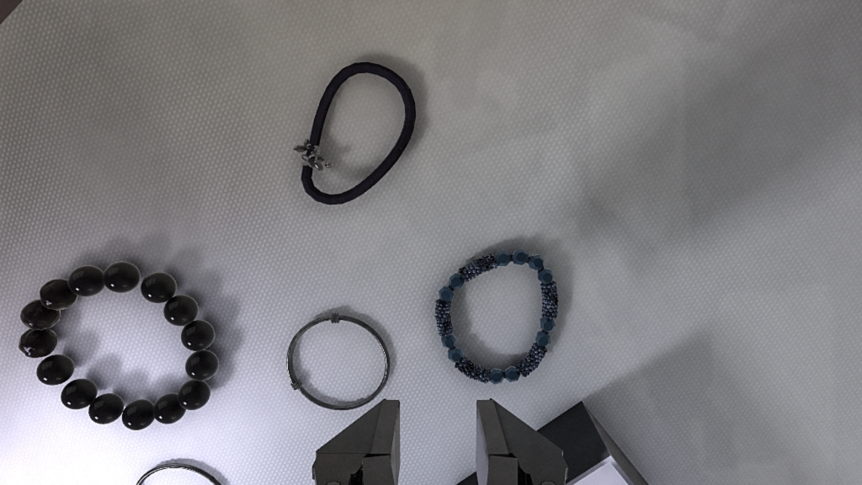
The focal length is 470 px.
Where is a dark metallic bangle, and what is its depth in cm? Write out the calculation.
Location: (300, 332)
Opposite edges: (296, 334), (381, 390)
Apparent size = sqrt((381 - 296)^2 + (390 - 334)^2) = 102 px
True size ≈ 5.1 cm
Distance = focal length * true size / apparent size = 470 * 5.1 / 102 = 23.5 cm
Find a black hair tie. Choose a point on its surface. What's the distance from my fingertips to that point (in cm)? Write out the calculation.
Where the fingertips would meet: pixel (437, 434), depth ≈ 17.6 cm
Black hair tie: pixel (315, 193), depth ≈ 20.9 cm
Ahead = object depth - fingertip depth = 20.9 - 17.6 = 3.3 cm
Right of the fingertips ≈ -5.3 cm
Down from the fingertips ≈ -9.3 cm
Straight-line distance = sqrt(ahead^2 + right^2 + down^2) = sqrt(3.3^2 + (-5.3)^2 + (-9.3)^2) = 11.2 cm
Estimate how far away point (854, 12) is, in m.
0.199
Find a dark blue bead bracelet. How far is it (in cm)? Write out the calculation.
Location: (543, 272)
Opposite edges: (485, 255), (512, 381)
Apparent size = sqrt((512 - 485)^2 + (381 - 255)^2) = 129 px
True size ≈ 6.4 cm
Distance = focal length * true size / apparent size = 470 * 6.4 / 129 = 23.3 cm
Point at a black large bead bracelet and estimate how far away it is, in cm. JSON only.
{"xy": [191, 333], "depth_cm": 22.2}
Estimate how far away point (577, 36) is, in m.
0.204
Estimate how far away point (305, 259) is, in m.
0.228
